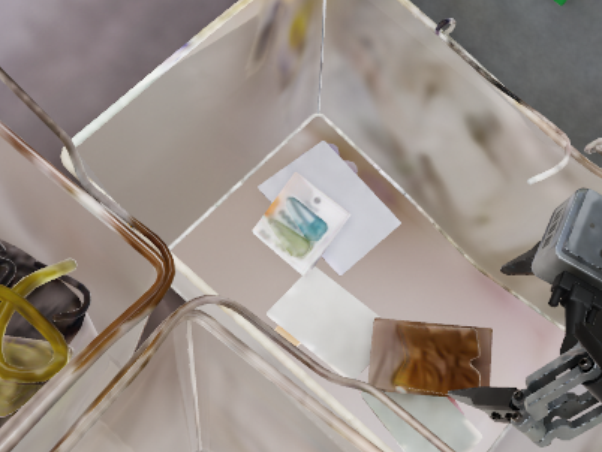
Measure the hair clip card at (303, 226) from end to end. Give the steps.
Real span: about 6.0 cm
Edge pixels: (272, 203), (329, 246)
Span in the image = sqrt((329 - 272)^2 + (246 - 203)^2) = 71 px
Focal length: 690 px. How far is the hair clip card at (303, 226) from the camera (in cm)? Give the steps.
Distance = focal length * real span / span in the image = 690 * 6.0 / 71 = 58.3 cm
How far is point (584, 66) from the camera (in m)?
0.462
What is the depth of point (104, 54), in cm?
62.2
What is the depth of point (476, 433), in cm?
54.7
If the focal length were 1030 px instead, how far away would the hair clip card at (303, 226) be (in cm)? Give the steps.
Distance = focal length * real span / span in the image = 1030 * 6.0 / 71 = 87.0 cm
